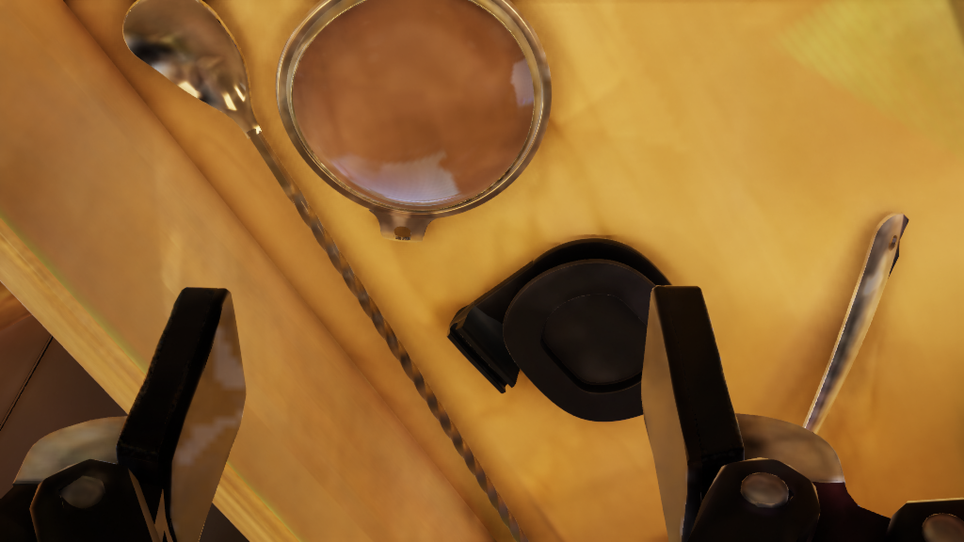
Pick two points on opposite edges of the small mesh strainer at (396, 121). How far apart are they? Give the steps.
True size ≈ 7.5 cm
Endpoints: (281, 121), (548, 121)
Size in pixels = 548 - 281 = 267 px
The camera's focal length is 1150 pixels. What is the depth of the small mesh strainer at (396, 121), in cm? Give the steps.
Depth = focal length * true size / size in pixels = 1150 * 7.5 / 267 = 32.3 cm
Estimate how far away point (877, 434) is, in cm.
39.5
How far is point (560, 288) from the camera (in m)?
0.347
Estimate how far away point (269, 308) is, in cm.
34.9
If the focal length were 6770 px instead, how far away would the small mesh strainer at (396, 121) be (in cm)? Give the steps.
Depth = focal length * true size / size in pixels = 6770 * 7.5 / 267 = 190.2 cm
